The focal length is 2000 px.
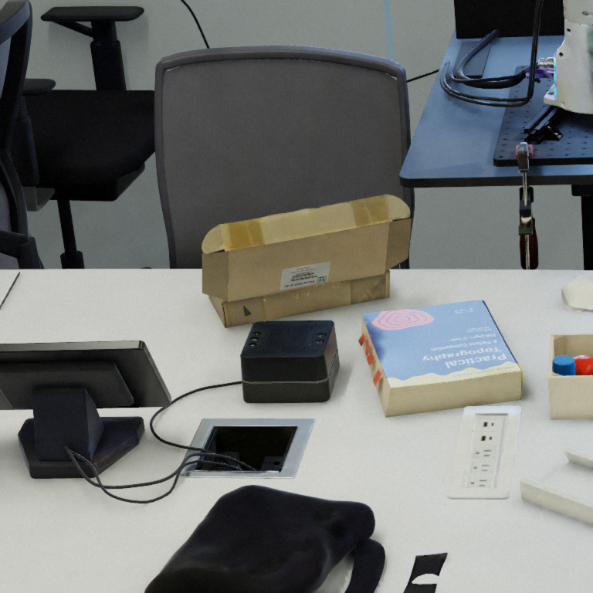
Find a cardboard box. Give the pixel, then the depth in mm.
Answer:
(341, 267), 2977 mm

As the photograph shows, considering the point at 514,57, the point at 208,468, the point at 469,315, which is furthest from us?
the point at 514,57

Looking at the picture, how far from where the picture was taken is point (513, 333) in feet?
9.48

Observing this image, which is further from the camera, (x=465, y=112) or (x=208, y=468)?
(x=465, y=112)

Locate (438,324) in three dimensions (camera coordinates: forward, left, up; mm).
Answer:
(2836, -202, -40)

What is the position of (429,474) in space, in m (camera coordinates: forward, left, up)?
(2.538, -0.169, -0.226)

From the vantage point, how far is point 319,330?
2.79 meters

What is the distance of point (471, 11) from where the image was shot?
12.048 ft

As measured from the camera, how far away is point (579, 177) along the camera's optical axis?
303.6cm

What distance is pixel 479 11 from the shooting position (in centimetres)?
367.0

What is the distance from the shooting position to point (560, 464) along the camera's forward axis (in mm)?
2531

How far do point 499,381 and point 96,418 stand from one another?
0.54 m

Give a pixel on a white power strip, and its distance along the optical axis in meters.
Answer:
(489, 457), 2.563 meters

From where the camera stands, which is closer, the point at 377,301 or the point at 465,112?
the point at 377,301

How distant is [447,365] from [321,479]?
0.28 m

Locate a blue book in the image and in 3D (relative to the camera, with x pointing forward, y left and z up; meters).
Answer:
(421, 374), at (2.697, -0.169, -0.106)

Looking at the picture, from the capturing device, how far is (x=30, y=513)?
2539mm

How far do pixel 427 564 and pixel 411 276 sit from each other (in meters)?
0.84

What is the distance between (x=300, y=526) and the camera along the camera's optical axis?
234.4 centimetres

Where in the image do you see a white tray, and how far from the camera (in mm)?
(568, 480), 2476 mm

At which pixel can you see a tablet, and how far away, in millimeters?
[32, 384], 2602 millimeters

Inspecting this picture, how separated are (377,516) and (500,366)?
35.0cm
